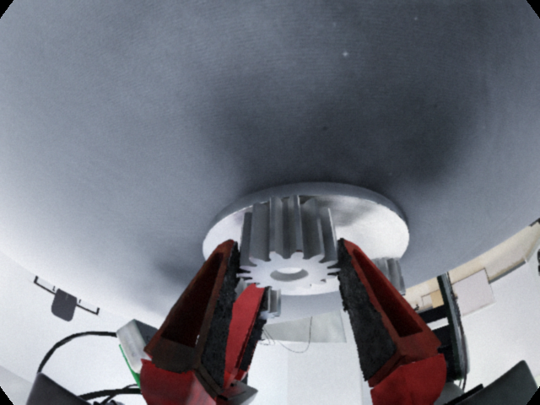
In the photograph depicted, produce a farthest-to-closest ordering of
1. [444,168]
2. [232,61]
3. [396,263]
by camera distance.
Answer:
[396,263]
[444,168]
[232,61]

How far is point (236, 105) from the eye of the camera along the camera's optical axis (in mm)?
71

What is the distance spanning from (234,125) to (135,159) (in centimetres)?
5.1

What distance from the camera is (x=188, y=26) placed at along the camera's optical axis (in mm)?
50

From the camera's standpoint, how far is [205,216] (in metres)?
0.120

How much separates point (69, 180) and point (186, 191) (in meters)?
0.084

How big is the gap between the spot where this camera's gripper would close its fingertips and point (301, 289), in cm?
10.1

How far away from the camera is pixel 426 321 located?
36.8 cm

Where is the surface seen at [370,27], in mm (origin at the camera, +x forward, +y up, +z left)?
(48, 52, -30)

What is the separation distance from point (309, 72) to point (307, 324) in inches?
71.17

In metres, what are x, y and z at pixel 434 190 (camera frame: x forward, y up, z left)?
(0.098, 0.007, -0.088)

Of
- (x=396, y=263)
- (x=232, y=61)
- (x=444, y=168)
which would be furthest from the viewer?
(x=396, y=263)

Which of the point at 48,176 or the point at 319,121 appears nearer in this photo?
the point at 319,121

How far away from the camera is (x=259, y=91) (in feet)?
0.221

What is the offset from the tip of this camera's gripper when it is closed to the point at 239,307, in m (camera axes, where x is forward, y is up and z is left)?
(0.036, -0.043, 0.028)

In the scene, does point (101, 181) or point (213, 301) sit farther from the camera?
point (101, 181)

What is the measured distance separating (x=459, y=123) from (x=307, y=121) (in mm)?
67

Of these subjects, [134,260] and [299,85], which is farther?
[134,260]

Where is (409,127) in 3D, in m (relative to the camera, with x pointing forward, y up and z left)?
(0.073, 0.029, -0.054)

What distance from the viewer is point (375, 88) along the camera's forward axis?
6.3 centimetres

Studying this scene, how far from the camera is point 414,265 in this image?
169 millimetres

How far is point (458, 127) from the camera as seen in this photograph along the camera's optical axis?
68 millimetres

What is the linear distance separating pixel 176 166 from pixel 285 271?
0.066 metres

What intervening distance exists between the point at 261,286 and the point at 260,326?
3.87 inches

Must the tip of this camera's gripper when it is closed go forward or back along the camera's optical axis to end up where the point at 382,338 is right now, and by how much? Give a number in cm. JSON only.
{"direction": "back", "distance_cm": 5.0}

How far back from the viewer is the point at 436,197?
3.99 inches

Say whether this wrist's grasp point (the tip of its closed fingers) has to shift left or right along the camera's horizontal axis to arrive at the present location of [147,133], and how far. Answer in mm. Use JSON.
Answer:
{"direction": "left", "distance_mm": 58}
